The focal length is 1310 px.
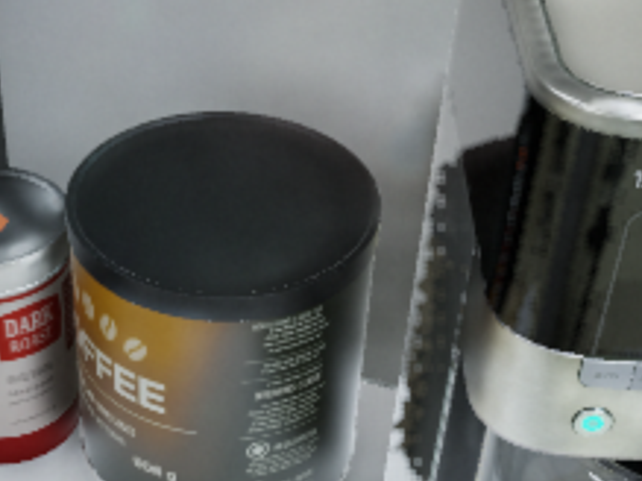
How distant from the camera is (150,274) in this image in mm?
611

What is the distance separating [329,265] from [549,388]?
20.4 cm

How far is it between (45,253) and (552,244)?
1.077 feet

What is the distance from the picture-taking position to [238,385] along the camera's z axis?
0.635 meters

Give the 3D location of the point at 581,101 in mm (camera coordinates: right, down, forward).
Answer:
(72, -39, 378)

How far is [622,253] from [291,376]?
271 mm

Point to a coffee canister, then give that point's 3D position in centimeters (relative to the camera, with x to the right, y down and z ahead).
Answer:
(162, 420), at (-7.9, 9.0, 65.4)

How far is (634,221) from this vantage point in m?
0.394

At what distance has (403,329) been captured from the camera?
0.852 m

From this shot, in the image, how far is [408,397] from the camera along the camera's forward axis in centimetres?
63.2

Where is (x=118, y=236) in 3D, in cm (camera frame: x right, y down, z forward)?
(-9.8, -0.2, 63.2)

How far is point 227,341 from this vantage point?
0.617 m

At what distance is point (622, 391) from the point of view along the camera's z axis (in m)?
0.434

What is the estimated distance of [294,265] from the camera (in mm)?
623
